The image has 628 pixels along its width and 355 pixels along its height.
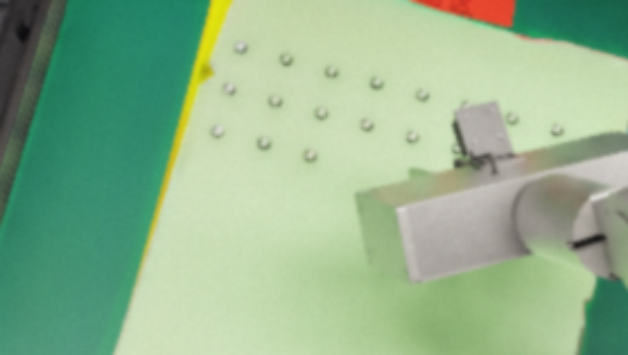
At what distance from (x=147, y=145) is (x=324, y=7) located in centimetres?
15.7

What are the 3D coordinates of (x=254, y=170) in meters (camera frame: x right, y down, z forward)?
(-0.039, -0.004, 1.450)

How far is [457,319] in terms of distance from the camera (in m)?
1.42

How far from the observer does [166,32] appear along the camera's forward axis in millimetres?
1488

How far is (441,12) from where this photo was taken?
1.52 meters

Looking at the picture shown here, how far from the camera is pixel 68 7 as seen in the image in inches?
58.52

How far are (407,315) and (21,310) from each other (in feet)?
0.79

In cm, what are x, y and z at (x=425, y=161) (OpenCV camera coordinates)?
(7.3, -1.0, 146.8)

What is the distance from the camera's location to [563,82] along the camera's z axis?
4.940ft

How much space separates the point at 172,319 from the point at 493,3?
12.66 inches

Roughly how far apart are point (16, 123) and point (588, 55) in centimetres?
40.5

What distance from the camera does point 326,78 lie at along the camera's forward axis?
148.5 cm

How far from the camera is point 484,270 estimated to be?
144.0 cm

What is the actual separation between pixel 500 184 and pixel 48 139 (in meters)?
0.35

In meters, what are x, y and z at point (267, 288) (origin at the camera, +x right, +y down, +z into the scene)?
(-0.029, 0.070, 1.417)

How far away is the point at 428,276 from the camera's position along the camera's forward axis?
1221 millimetres

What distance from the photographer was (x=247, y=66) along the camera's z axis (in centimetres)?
148.1

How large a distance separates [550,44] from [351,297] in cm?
23.5
